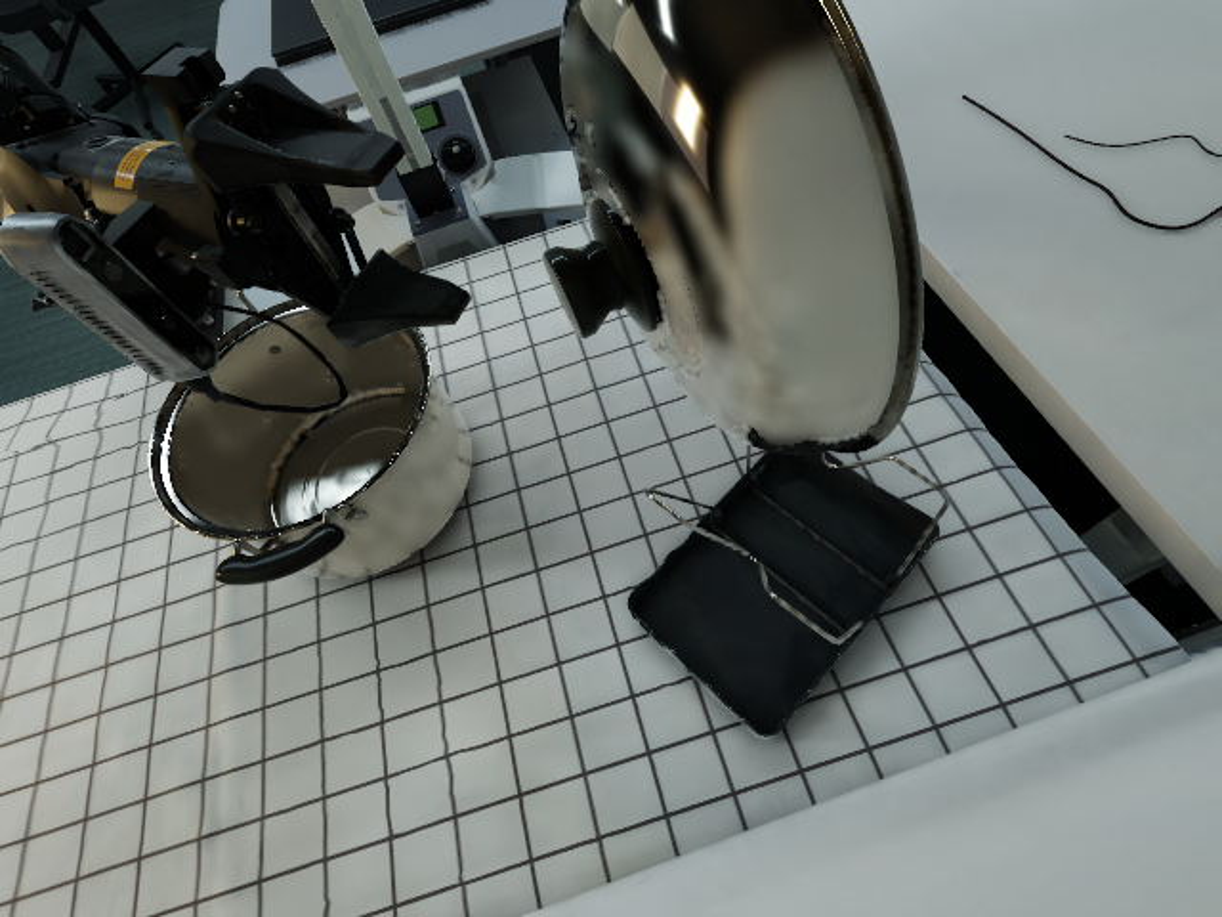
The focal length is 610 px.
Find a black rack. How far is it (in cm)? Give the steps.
Position in the image: (753, 549)
Edge pixels: (673, 657), (837, 458)
Size in the image = √((837 - 673)² + (657 - 458)²) = 258 px
Actual size ≈ 18.9 cm
Distance from the camera = focal length × actual size / size in the image = 610 × 18.9 / 258 = 44.7 cm
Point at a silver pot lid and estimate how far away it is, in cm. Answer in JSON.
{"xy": [787, 316], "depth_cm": 17.0}
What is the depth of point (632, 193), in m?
0.197
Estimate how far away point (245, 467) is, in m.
0.556
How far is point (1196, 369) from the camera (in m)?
0.508
